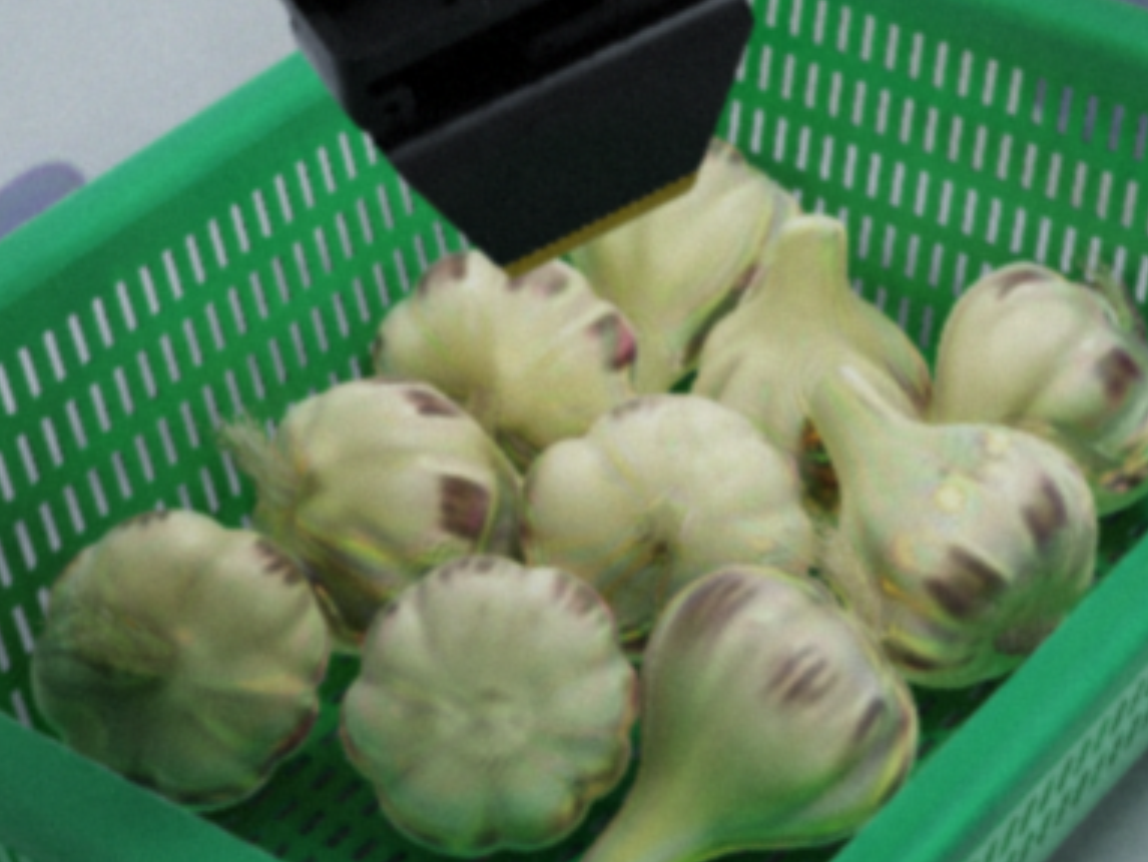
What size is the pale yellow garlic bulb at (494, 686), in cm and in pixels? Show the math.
Real span: about 6.2 cm
Edges: (458, 855), (521, 565)
Span in the image = sqrt((521 - 458)^2 + (855 - 565)^2) = 297 px
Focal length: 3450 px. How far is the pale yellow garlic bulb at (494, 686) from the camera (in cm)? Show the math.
Distance = focal length * real span / span in the image = 3450 * 6.2 / 297 = 72.0 cm
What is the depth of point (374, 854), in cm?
74.3
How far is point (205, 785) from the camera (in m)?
0.73
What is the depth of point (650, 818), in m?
0.72
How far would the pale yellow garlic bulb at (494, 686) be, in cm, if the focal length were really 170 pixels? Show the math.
Distance = focal length * real span / span in the image = 170 * 6.2 / 297 = 3.5 cm
